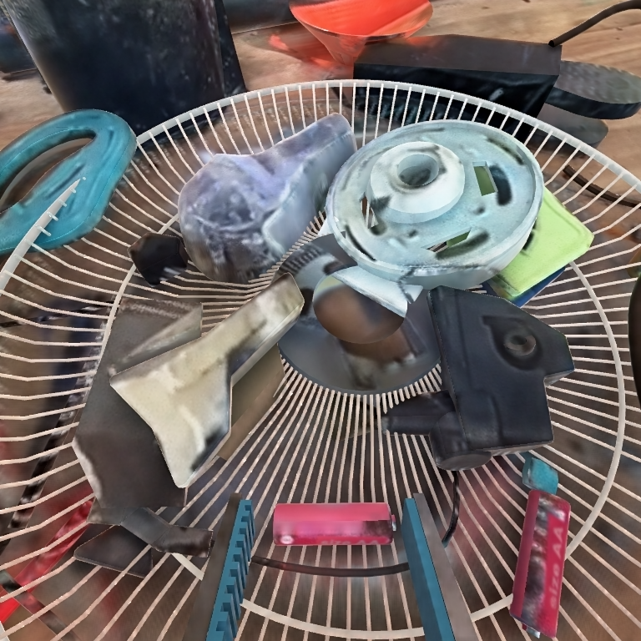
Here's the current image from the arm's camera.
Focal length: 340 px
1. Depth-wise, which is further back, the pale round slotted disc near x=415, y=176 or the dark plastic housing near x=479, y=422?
the pale round slotted disc
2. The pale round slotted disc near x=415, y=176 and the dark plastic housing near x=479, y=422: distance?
13.1 cm
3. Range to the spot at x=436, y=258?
16.6 cm
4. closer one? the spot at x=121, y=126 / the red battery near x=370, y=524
the red battery near x=370, y=524
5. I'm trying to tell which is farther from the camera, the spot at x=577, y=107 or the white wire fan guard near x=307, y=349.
the spot at x=577, y=107
